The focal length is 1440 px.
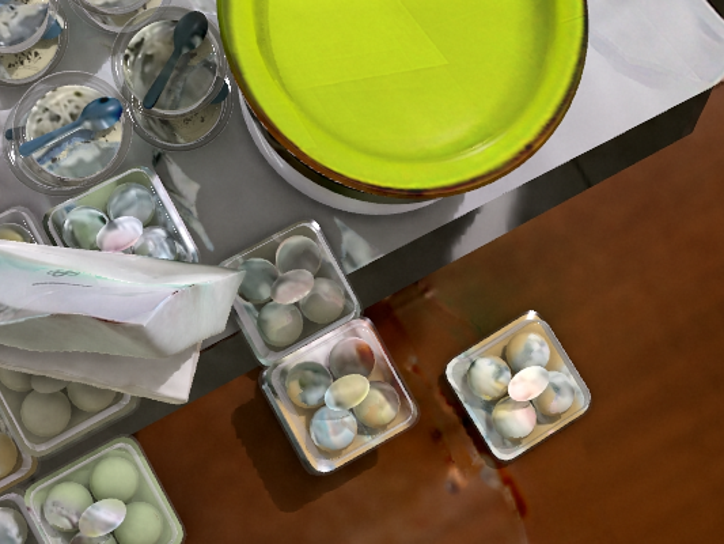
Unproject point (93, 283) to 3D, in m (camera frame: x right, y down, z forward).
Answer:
(-0.167, 0.007, 0.889)

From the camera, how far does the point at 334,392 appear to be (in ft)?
3.246

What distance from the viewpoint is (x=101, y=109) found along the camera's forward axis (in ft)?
3.181

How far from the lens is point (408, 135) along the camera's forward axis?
0.916 meters

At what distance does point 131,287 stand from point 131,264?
3.00 inches

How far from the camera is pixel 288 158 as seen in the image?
0.998 metres

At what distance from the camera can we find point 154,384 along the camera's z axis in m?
0.937

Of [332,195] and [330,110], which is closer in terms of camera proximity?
[330,110]

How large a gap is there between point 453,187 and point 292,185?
196 mm

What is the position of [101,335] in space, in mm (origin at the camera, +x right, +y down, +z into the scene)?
(-158, 38, 867)

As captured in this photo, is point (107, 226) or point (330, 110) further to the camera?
point (107, 226)

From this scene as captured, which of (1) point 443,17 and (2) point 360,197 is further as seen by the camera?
(2) point 360,197

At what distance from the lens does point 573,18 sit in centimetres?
94.8

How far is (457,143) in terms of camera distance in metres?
0.924

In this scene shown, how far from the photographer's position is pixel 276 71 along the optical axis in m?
0.899

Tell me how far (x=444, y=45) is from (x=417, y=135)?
6.3 centimetres

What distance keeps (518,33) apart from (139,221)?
0.285 meters
